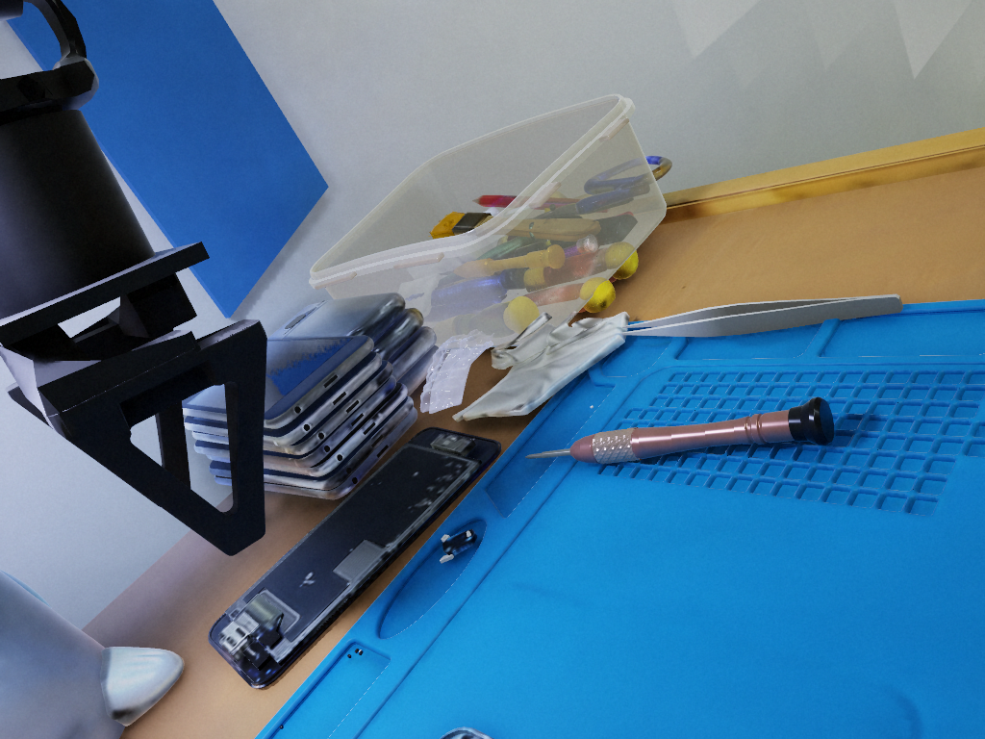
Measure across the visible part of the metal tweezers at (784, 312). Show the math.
Real span: about 11.7 cm
Edges: (621, 333), (901, 298)
Span in the image = sqrt((901 - 621)^2 + (333 - 298)^2) = 282 px
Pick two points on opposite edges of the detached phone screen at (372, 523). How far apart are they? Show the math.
Real span: about 13.4 cm
Edges: (230, 665), (463, 433)
Span in the image = sqrt((463 - 230)^2 + (665 - 433)^2) = 329 px
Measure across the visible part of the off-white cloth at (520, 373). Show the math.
Real span: about 8.4 cm
Edges: (456, 421), (596, 318)
Span in the image = sqrt((596 - 456)^2 + (421 - 318)^2) = 174 px
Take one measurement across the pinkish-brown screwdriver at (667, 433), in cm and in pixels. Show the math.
Real span: about 9.0 cm
Edges: (576, 441), (832, 420)
Span in the image = sqrt((832 - 576)^2 + (441 - 420)^2) = 257 px
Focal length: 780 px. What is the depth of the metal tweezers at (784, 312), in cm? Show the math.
Distance = focal length * real span / span in the image = 780 * 11.7 / 282 = 32.4 cm
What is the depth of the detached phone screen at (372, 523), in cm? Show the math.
Distance = focal length * real span / span in the image = 780 * 13.4 / 329 = 31.8 cm
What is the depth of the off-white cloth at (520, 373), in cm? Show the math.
Distance = focal length * real span / span in the image = 780 * 8.4 / 174 = 37.7 cm
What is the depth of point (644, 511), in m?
0.26
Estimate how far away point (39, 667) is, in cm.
28.3
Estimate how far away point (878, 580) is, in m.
0.19
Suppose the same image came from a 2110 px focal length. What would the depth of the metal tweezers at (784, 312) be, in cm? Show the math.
Distance = focal length * real span / span in the image = 2110 * 11.7 / 282 = 87.5 cm
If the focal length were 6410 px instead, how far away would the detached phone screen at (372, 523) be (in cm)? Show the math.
Distance = focal length * real span / span in the image = 6410 * 13.4 / 329 = 261.1 cm
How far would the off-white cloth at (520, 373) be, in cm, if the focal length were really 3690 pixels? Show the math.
Distance = focal length * real span / span in the image = 3690 * 8.4 / 174 = 178.1 cm
